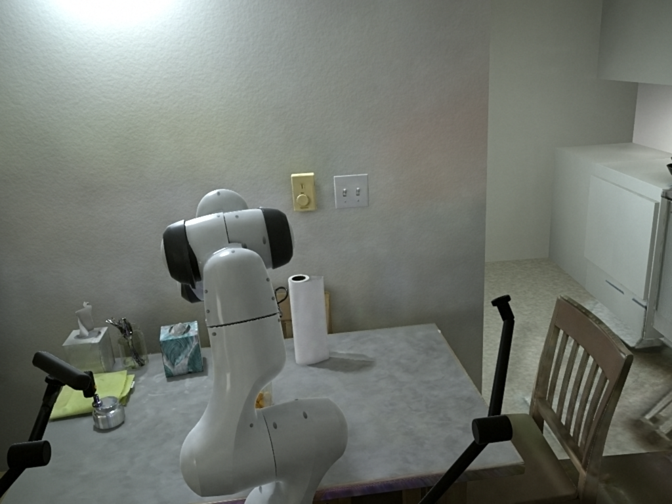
The white paper towel roll at [304, 308] and the clear glass jar at [133, 357]: distance (meters)? Answer in a sentence. Answer: The distance from the white paper towel roll at [304, 308] to the clear glass jar at [133, 357] is 0.57 m.
how wide would u say the teal tissue box at [176, 361] is
(in meters) Answer in a sentence. Answer: A gripper closing on the teal tissue box at [176, 361] needs an opening of about 0.12 m.
How long does the white paper towel roll measure from end to end (meters)? Answer in a sentence. Answer: Physically, the white paper towel roll is about 0.29 m in length.
Let me know whether the white paper towel roll exceeds 0.2 m in width. Yes or no? Answer: No
